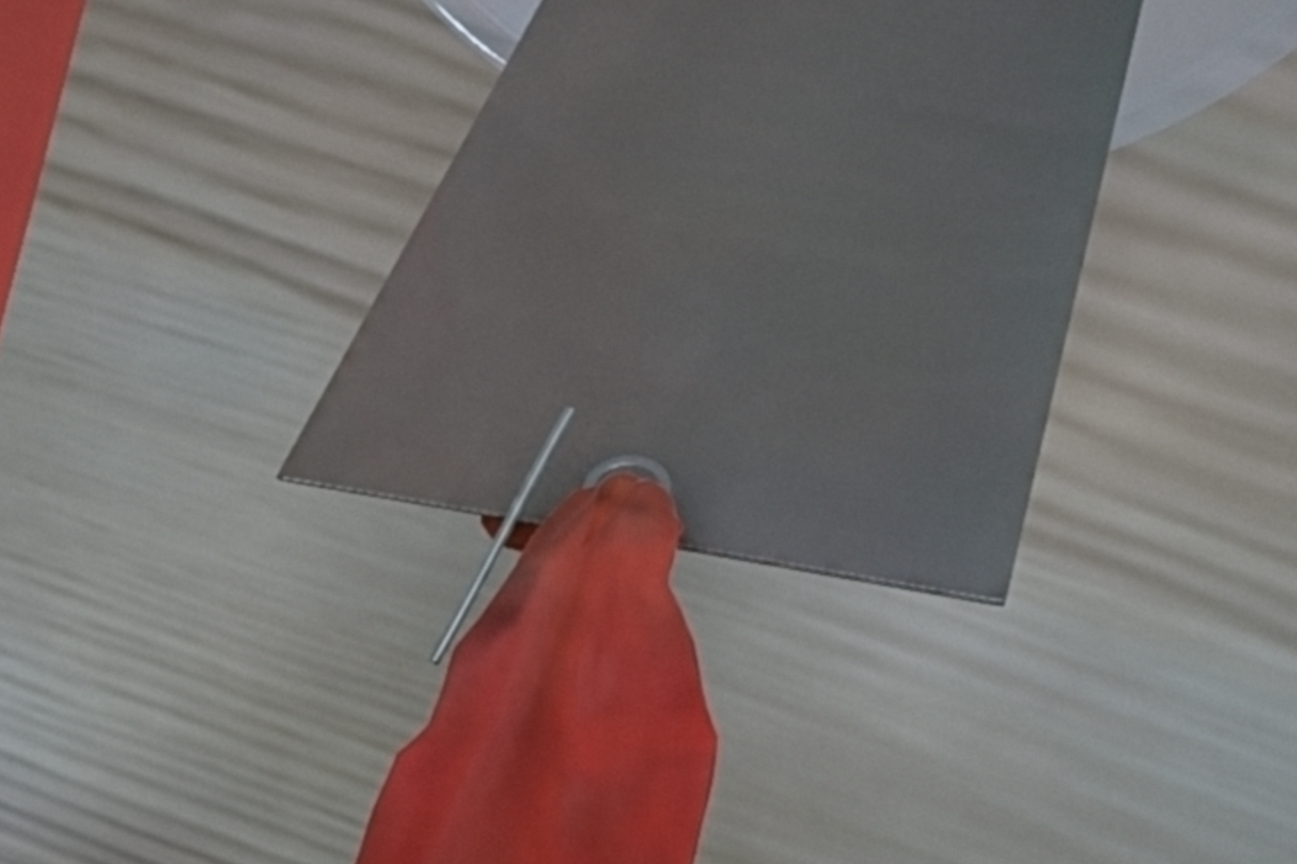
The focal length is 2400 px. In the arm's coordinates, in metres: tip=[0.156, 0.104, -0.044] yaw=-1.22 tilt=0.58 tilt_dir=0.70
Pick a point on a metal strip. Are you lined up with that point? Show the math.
Metal strip: at (877, 175)
Going straight down, the gripper lands at: (719, 171)
Error right in the picture ≈ 0.010 m
Error up in the picture ≈ -0.001 m
Picture right, in the arm's axes = (cos(yaw), sin(yaw)) = (cos(-1.22), sin(-1.22)) = (0.344, -0.939)
Picture up, in the arm's axes = (-sin(yaw), cos(yaw)) = (0.939, 0.344)
Move = error right * picture right + error up * picture up = 0.010 * (0.344, -0.939) + (-0.001) * (0.939, 0.344) = (0.003, -0.010) m
New position = tip + move = (0.156, 0.104) + (0.003, -0.010) = (0.159, 0.094) m
Length of the move = sqrt(0.003^2 + (-0.010)^2) = 0.010 m
Lined up (within 0.02 m)? 0.010 < 0.02, so yes
